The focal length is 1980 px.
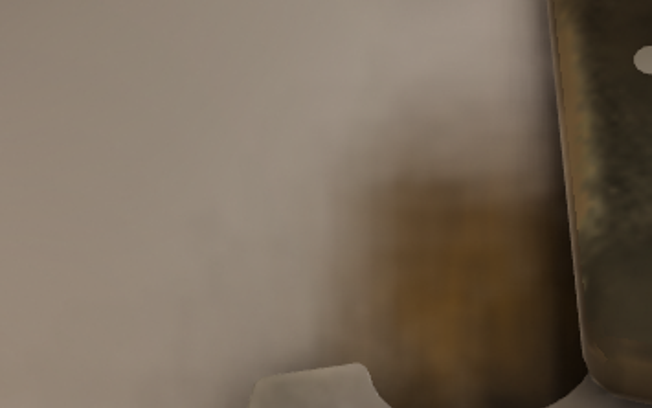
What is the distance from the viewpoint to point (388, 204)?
30.4cm

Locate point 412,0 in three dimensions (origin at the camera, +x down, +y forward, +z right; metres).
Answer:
(-0.033, 0.328, 0.014)

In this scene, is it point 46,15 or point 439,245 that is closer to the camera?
point 439,245

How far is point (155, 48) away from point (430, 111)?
48 mm

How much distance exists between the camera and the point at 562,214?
299 mm

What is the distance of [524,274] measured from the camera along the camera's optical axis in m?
0.293

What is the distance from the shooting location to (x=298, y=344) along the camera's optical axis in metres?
0.290

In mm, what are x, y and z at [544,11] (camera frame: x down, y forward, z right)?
(-31, 323, 35)

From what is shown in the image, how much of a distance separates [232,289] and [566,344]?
0.051m

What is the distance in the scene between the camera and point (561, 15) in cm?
30.3

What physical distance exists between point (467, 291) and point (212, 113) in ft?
0.179

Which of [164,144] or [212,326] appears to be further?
[164,144]

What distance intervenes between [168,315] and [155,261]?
10 millimetres

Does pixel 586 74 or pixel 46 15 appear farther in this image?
pixel 46 15

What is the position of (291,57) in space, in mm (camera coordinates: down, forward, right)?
(-24, 324, -6)

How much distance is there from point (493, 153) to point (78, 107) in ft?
0.224

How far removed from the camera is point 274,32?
1.074ft

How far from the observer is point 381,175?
30.7 centimetres

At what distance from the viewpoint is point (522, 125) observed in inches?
12.20

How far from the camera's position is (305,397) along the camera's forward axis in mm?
281

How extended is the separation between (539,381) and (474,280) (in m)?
0.020
